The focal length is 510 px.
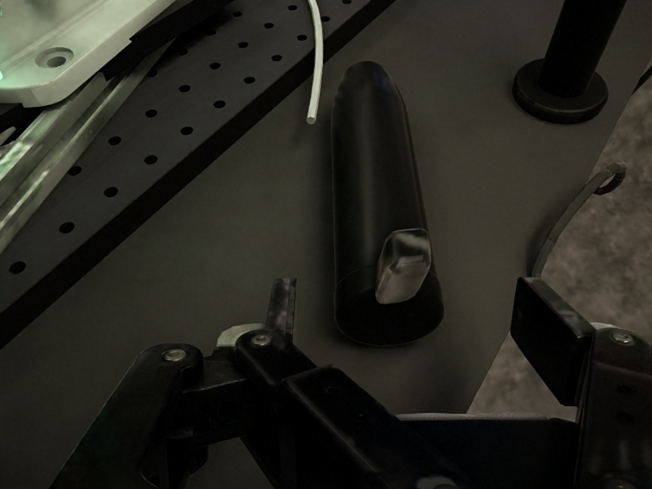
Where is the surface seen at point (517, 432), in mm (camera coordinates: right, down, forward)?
(35, 34, 93)

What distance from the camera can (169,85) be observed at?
0.937ft

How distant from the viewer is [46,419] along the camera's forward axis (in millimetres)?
190

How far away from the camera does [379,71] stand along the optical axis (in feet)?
0.85

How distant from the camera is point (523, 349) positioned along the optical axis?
0.517 feet

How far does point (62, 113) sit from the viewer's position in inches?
9.19

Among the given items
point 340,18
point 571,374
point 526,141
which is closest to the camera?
point 571,374

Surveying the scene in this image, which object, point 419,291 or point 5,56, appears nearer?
point 419,291

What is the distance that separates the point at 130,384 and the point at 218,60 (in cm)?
24.1

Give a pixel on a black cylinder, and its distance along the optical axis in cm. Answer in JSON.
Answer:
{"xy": [368, 189], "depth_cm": 20.4}

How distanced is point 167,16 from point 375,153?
0.473ft

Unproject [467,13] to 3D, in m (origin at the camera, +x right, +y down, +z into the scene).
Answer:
(0.098, -0.160, 0.356)

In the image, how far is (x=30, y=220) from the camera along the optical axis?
0.23 metres

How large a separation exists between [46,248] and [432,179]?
18.1 cm

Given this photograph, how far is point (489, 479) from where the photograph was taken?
83mm

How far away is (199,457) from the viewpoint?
11.5cm

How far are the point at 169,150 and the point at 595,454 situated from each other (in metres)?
0.23

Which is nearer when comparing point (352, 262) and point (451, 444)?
point (451, 444)
